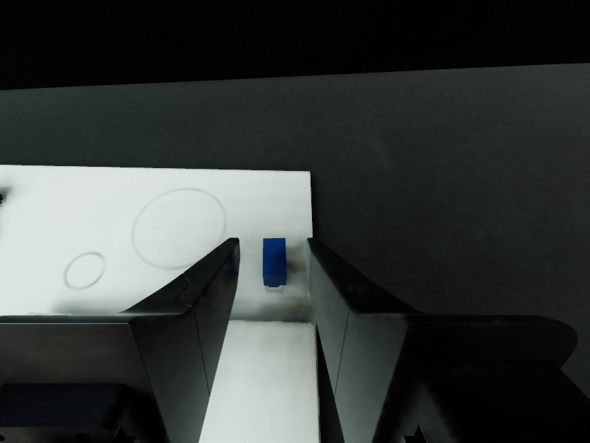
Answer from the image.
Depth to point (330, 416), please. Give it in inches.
roughly 5.3 inches

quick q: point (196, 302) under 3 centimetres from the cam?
no

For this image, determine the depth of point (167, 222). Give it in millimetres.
roughly 176 millimetres

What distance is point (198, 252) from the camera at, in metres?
roughly 0.166 metres

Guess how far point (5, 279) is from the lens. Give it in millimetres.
roughly 149 millimetres

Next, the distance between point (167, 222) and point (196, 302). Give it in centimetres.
roughly 12.7 centimetres

